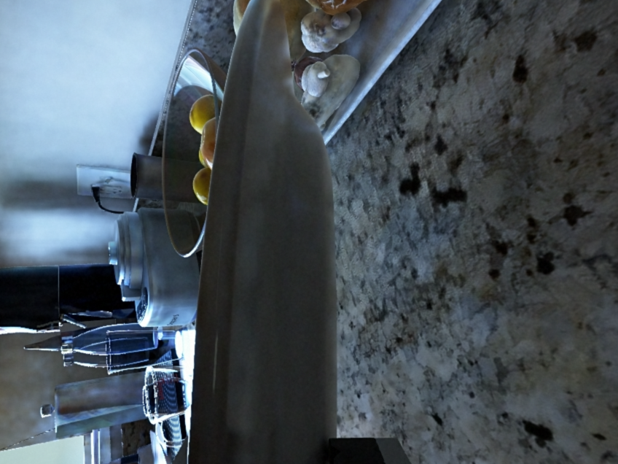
Q: what sideways move puts the gripper in line with the pale produce @ 334,83?
A. right by 37 mm
B. left by 37 mm
A: A.
Q: What vertical offset, in the gripper frame, lies between the pale produce @ 334,83 and the gripper's approach axis?
A. down by 196 mm
B. up by 196 mm
A: B.
Q: Forward distance along the approach axis, fingertips to the pale produce @ 334,83?
A. 538 mm
B. 1935 mm
C. 284 mm
D. 1020 mm
A: C.
